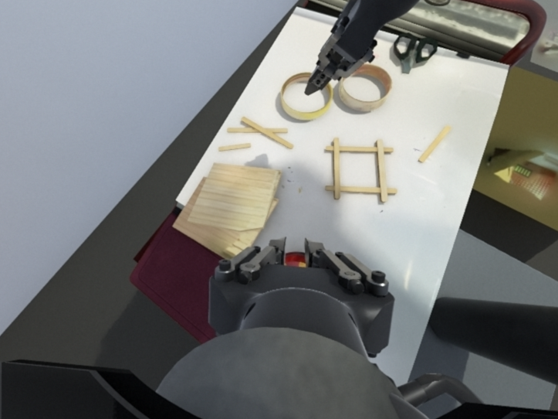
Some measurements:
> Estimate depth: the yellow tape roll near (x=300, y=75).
44.3 cm
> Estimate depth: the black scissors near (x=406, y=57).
45.5 cm
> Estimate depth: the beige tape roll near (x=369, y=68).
44.4 cm
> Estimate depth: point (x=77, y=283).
104.4 cm
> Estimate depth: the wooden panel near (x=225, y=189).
37.8 cm
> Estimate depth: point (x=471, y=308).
60.3 cm
